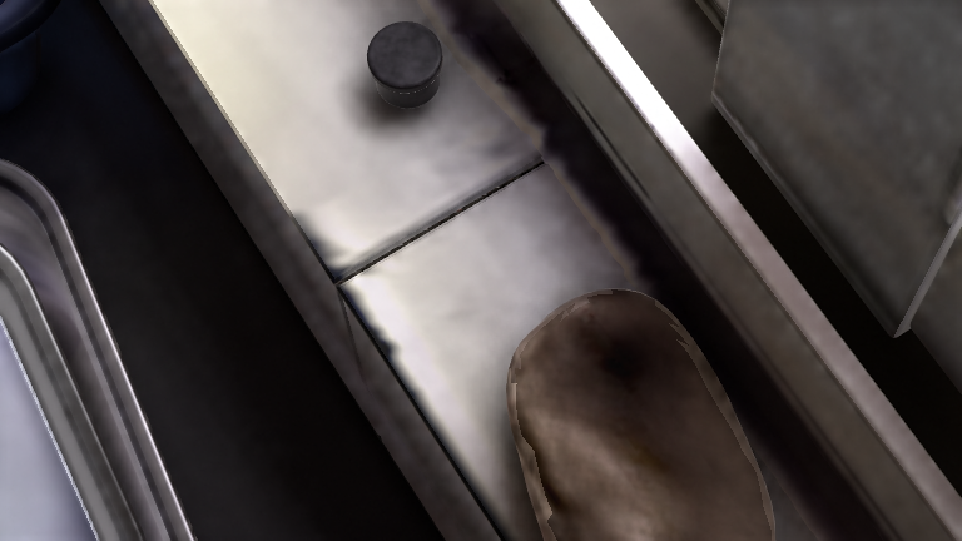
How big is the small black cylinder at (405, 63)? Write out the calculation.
True size ≈ 1.5 cm
Endpoints: (405, 21), (405, 108)
Size in the image = 108 − 21 = 87 px
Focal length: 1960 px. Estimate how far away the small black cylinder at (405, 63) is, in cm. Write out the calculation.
Distance from the camera = focal length × true size ÷ size in the image = 1960 × 1.5 ÷ 87 = 33.8 cm
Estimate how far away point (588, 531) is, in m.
0.30
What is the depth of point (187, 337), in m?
0.44
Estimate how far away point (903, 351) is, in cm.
30.0
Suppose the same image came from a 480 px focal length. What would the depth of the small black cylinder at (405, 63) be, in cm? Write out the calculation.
Distance from the camera = focal length × true size ÷ size in the image = 480 × 1.5 ÷ 87 = 8.3 cm
